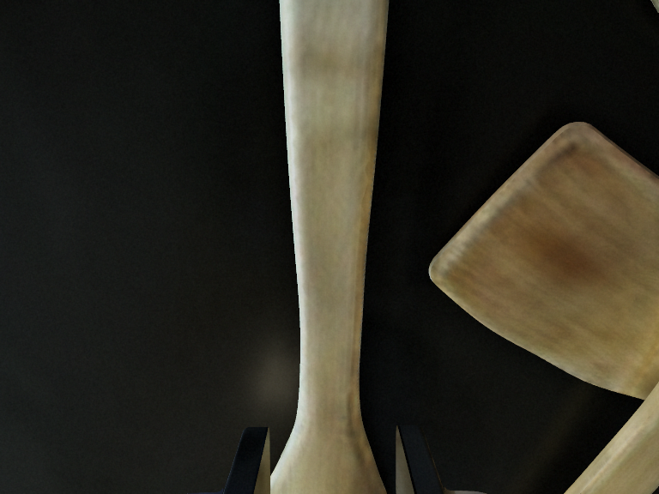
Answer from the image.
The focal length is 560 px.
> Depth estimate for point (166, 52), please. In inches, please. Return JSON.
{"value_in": 5.2}
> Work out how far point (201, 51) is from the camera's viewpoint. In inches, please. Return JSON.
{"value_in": 5.2}
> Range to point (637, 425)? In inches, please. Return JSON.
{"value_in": 6.9}
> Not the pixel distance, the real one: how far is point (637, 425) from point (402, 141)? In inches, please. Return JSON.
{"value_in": 4.6}
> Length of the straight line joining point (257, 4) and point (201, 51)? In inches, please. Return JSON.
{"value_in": 0.7}
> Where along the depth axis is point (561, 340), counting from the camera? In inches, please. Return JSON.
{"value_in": 6.7}
